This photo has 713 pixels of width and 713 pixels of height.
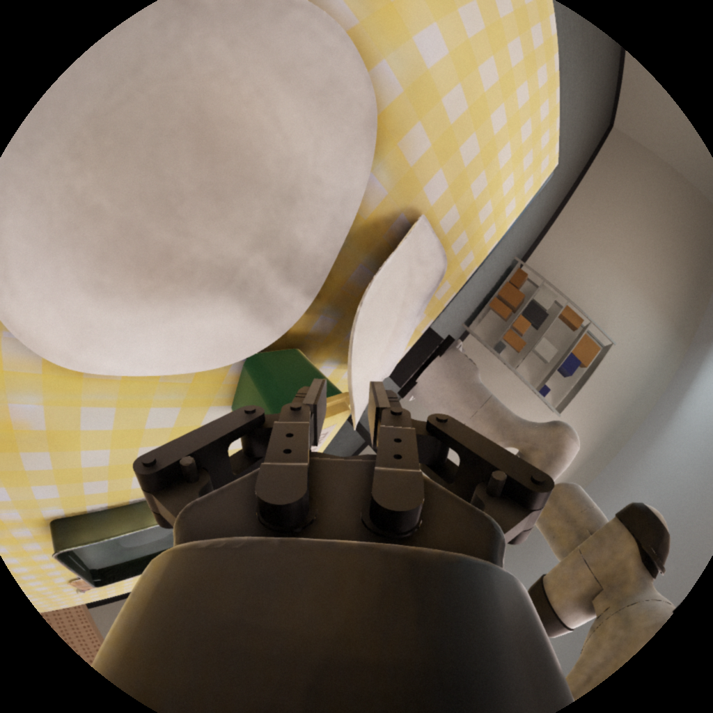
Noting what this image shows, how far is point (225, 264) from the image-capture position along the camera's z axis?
0.14 m

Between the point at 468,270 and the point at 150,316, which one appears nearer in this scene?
the point at 150,316

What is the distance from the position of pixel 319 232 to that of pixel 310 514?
0.491 ft

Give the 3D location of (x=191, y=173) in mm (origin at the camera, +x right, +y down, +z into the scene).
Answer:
(-72, -80, 90)

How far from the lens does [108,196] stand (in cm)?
6.9

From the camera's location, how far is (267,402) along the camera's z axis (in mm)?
185

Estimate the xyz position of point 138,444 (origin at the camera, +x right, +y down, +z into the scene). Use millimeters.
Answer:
(-182, 73, 177)

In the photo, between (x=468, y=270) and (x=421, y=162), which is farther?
(x=468, y=270)

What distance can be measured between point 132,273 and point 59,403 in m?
0.10

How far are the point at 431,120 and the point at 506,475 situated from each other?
21.6 centimetres

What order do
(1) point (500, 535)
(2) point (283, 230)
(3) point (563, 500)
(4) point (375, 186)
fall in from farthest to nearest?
(3) point (563, 500), (4) point (375, 186), (2) point (283, 230), (1) point (500, 535)

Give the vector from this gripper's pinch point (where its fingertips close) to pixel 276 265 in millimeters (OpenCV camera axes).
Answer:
(-43, -79, 5)

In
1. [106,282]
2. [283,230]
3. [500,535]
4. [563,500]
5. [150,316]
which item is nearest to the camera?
[500,535]

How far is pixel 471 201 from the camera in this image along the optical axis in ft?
0.82

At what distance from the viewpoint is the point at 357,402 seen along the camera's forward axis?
276 mm

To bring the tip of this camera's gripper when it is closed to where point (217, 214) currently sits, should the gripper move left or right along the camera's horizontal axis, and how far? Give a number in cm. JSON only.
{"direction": "left", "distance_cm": 6.3}

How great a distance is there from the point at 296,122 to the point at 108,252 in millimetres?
107

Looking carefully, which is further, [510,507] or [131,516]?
[131,516]

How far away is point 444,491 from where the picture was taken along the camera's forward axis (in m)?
0.07

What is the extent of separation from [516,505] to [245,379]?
0.639ft

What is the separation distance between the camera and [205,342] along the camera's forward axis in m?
0.15

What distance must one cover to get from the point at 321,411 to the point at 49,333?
5.72 inches

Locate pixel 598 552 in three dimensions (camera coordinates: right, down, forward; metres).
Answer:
(0.284, 0.230, 0.183)

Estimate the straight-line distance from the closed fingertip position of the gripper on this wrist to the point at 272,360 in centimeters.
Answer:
8.5

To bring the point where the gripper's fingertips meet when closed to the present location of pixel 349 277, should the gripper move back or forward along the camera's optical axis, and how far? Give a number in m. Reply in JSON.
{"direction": "forward", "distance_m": 0.068}

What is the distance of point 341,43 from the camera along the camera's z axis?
0.212 ft

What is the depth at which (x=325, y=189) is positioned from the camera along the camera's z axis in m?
0.14
